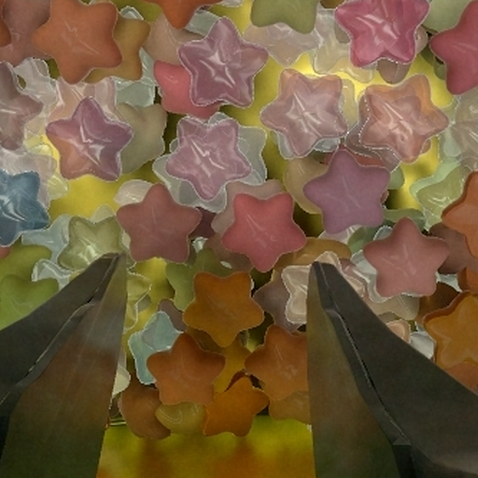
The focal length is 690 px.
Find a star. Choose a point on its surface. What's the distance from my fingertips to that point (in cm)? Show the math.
Where the fingertips would meet: pixel (215, 239), depth ≈ 13.9 cm
Star: pixel (214, 297), depth ≈ 16.7 cm
Forward = object depth - fingertip depth = 16.7 - 13.9 = 2.8 cm
Right of the fingertips ≈ -0.1 cm
Down from the fingertips ≈ 1.5 cm
Straight-line distance = sqrt(forward^2 + right^2 + down^2) = sqrt(2.8^2 + (-0.1)^2 + 1.5^2) = 3.2 cm
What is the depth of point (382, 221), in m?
0.163
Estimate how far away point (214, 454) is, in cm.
18.9
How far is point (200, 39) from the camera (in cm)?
15.7
